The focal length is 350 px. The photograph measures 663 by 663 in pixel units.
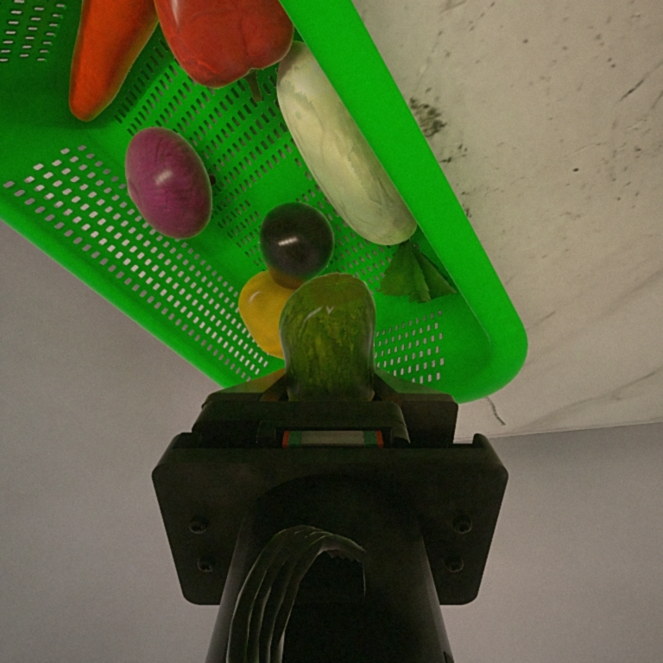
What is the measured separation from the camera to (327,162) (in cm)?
20.5

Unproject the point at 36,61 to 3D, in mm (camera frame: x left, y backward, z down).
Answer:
(194, -230, -177)

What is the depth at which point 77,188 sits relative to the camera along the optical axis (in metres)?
0.264

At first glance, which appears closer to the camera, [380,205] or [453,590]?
[453,590]

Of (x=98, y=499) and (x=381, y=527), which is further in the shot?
(x=98, y=499)

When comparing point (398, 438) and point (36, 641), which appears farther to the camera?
point (36, 641)

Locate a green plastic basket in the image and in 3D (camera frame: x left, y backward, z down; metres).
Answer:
(359, 79), at (-0.011, -0.132, -0.095)

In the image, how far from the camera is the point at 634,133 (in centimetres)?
20.2

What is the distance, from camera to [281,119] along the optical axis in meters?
0.239

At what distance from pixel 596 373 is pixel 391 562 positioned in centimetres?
35.4

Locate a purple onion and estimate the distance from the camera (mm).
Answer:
(184,192), 236 mm

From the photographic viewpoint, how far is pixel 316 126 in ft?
0.636

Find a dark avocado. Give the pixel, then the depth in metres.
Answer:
(296, 233), 0.244 metres

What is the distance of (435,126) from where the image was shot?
0.224 meters

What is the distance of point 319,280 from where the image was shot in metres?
0.150

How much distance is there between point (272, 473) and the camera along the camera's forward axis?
99 mm

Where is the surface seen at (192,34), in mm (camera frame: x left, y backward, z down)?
(63, -158, -134)

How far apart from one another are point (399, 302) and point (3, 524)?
40.2 cm

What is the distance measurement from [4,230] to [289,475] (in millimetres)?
457

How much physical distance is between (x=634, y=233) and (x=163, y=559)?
0.539 m
